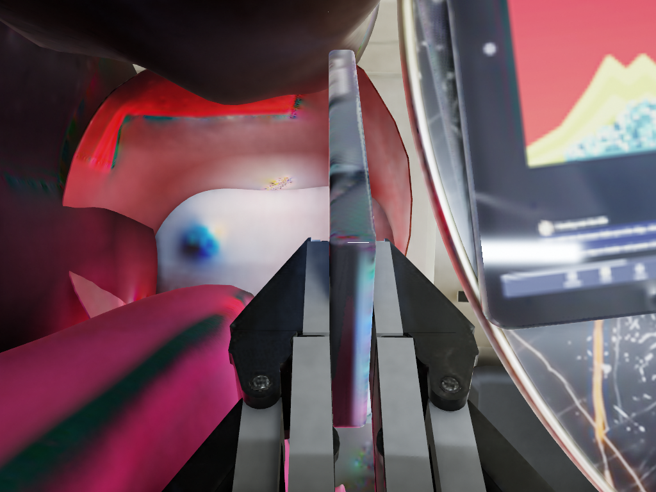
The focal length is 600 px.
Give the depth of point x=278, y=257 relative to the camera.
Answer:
Maybe 665 millimetres.
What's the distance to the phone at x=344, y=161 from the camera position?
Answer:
Estimated at 161 millimetres.
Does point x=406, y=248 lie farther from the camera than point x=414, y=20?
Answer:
yep
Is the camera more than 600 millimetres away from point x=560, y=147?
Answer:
nope
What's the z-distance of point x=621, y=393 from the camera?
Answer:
Its depth is about 309 millimetres.
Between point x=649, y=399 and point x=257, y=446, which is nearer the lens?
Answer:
Point x=257, y=446 is nearer.
